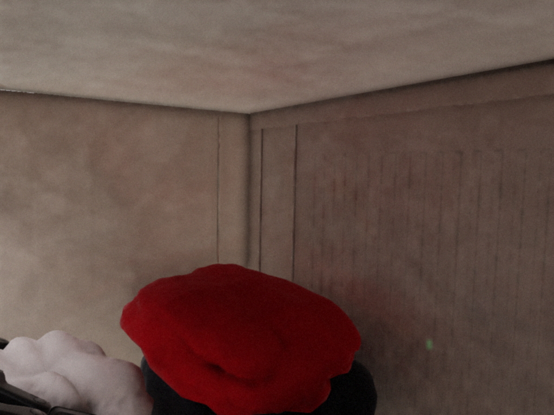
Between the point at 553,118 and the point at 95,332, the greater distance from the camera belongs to the point at 95,332.
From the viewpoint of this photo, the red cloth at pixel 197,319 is 24.3 centimeters away.
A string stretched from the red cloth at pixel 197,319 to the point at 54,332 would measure 9.4 centimeters.
